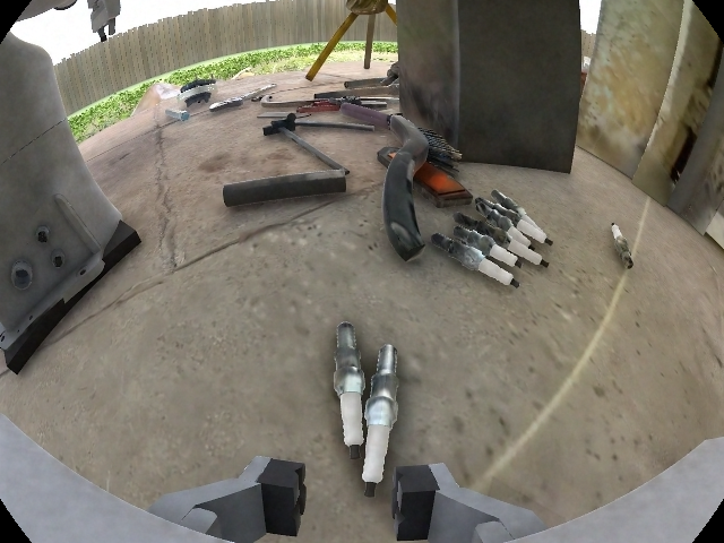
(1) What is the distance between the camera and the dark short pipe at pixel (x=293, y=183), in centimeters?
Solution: 28.0 cm.
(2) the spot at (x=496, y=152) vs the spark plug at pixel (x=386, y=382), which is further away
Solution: The spot at (x=496, y=152).
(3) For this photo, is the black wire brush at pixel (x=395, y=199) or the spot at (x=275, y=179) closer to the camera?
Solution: The black wire brush at pixel (x=395, y=199).
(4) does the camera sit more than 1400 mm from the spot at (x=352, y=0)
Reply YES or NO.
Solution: NO.
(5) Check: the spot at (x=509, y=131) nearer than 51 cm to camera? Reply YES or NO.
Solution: YES.
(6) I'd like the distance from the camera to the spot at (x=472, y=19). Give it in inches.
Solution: 9.3 in.
